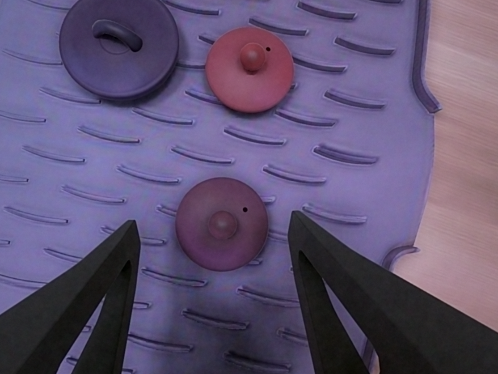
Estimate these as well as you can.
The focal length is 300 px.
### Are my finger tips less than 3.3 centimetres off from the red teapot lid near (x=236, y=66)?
no

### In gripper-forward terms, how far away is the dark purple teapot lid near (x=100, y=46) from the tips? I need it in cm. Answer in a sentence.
To be level with the dark purple teapot lid near (x=100, y=46), the gripper must still advance 7.7 centimetres.

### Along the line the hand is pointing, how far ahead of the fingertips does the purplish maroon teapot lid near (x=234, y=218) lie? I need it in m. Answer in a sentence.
The axial distance from the jaws to the purplish maroon teapot lid near (x=234, y=218) is 0.014 metres.

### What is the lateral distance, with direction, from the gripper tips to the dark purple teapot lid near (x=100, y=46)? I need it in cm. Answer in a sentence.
The lateral move that lines the hand up with the dark purple teapot lid near (x=100, y=46) is 5.3 centimetres to the left.

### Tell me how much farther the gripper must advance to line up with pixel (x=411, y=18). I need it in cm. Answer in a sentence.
For the fingertips to be even with pixel (x=411, y=18), the arm must advance 10.7 centimetres.

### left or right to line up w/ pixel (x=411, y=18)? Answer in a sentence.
To bring the tool in line with pixel (x=411, y=18), nudge it right.

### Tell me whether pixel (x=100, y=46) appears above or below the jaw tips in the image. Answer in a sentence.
Pixel (x=100, y=46) appears above the jaw tips in the image.

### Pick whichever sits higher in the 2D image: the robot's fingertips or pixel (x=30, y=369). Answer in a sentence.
In the 2D image, the robot's fingertips appear higher than pixel (x=30, y=369).

